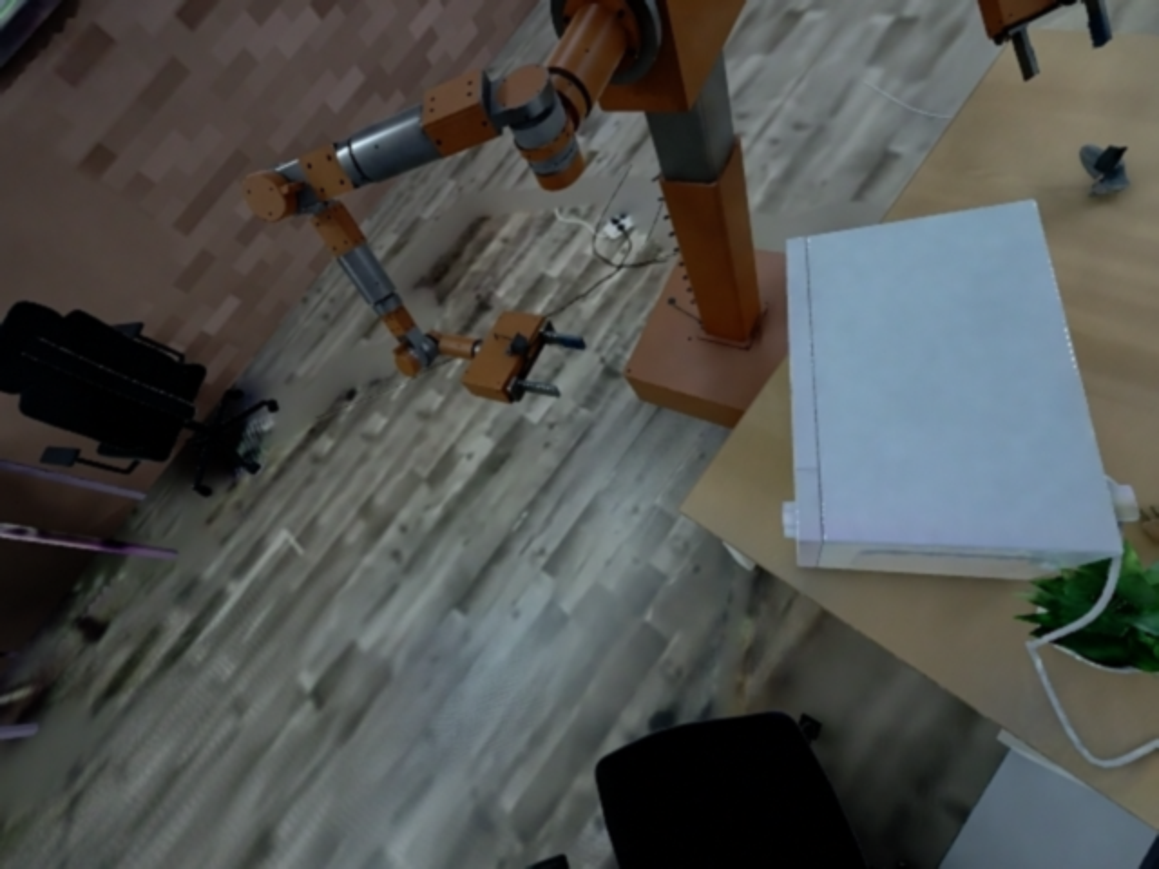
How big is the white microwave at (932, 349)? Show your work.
True size ≈ 48.8 cm
Endpoints: (911, 219), (970, 575)
Size in pixels = √((970 − 911)² + (575 − 219)²) = 361 px
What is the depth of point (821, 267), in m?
0.744
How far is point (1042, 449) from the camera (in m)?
0.568
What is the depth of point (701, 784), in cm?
104.8
